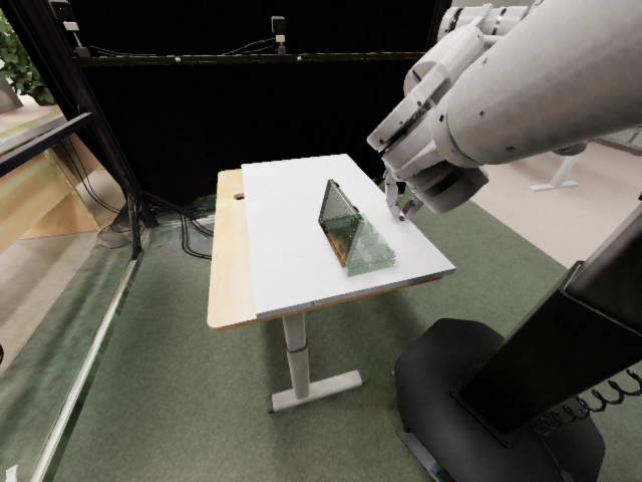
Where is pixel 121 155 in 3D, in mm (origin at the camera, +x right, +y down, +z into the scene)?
(-1218, -525, 1520)

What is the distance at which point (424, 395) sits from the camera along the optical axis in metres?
0.793

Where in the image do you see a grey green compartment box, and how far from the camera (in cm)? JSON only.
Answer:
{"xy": [351, 228], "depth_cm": 52.7}

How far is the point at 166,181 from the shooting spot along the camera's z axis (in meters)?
1.856

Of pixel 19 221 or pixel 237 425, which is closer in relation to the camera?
pixel 237 425

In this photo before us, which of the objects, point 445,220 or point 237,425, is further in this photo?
point 445,220

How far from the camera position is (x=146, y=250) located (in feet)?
5.544

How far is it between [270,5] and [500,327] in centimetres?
214.8

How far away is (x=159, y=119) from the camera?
5.247 feet

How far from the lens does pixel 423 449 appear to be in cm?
78.4

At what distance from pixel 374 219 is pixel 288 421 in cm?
83.1

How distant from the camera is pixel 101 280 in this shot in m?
1.481

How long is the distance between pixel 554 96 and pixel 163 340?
58.72 inches

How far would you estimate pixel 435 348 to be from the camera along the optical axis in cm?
90.9

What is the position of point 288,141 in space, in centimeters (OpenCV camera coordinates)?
(-25.5, -78.1, 194.4)

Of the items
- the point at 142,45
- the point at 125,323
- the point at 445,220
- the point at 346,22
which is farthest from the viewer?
the point at 445,220

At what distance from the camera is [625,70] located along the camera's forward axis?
11.2 centimetres

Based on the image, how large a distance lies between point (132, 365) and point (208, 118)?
1.471 metres
